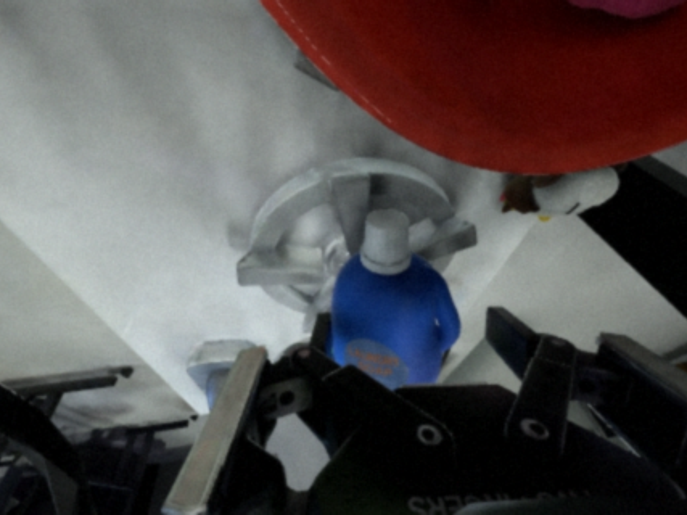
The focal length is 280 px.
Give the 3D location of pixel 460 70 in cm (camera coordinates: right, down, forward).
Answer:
(2.6, -4.2, 6.3)

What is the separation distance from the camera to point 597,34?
0.070 m

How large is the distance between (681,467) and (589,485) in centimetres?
2.9

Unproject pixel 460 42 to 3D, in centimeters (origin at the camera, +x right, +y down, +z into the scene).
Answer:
(2.8, -5.1, 6.6)

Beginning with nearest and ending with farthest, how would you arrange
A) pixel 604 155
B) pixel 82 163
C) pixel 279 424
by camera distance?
pixel 604 155 → pixel 82 163 → pixel 279 424

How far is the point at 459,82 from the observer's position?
6.0cm

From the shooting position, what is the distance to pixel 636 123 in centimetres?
6.0

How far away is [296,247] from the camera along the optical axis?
173mm

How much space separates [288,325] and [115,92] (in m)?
0.190

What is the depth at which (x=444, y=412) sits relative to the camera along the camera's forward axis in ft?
0.267

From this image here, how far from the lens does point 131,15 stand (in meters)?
0.095

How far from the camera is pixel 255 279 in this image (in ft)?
0.525

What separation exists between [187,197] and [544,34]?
0.152m

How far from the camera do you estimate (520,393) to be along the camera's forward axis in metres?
0.079

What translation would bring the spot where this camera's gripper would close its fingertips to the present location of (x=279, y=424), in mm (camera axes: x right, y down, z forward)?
(-124, 192, 219)

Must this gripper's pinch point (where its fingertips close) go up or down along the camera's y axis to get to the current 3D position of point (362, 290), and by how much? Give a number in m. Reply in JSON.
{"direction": "up", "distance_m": 0.019}

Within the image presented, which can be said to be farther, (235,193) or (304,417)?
(235,193)

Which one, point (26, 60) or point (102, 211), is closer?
point (26, 60)

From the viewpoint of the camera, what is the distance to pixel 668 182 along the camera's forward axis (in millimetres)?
271

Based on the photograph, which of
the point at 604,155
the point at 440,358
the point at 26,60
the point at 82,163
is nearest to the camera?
the point at 604,155

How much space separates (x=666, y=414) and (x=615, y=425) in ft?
0.079

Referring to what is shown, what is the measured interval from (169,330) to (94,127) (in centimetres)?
16.3

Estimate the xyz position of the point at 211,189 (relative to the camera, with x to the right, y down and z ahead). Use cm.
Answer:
(-6.5, -3.4, 14.4)

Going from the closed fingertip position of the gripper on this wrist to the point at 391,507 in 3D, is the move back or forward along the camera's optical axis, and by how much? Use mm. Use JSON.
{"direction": "back", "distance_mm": 111}

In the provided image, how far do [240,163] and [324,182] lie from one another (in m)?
0.040

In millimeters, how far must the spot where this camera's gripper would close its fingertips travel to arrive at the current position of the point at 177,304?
161

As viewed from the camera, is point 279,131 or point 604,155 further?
point 279,131
